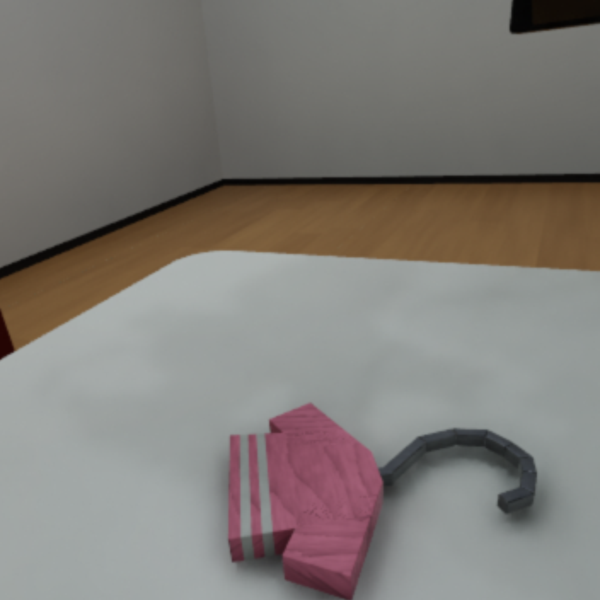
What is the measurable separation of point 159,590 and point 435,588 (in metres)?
0.062

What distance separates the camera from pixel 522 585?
0.114 metres

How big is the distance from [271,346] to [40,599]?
13.0 centimetres

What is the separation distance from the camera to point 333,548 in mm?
114

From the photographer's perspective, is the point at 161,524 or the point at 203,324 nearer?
the point at 161,524

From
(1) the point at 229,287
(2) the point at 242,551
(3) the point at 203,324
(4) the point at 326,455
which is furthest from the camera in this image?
(1) the point at 229,287

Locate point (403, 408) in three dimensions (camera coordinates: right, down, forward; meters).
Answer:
(0.034, 0.036, 0.177)

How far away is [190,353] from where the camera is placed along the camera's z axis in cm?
22.2

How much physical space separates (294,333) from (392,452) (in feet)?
0.291

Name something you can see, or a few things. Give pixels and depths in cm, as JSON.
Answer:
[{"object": "pink hooked ornament", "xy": [311, 510], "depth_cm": 12.5}]

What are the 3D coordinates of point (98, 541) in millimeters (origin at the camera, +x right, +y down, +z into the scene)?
(-53, 63, 128)

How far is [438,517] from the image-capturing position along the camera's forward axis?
0.132 meters

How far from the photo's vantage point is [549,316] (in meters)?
0.233

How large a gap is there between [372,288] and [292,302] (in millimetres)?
42

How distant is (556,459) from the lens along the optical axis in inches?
5.93

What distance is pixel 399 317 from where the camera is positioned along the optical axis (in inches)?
9.50

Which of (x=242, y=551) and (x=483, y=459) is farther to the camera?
(x=483, y=459)

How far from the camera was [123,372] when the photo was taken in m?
0.210
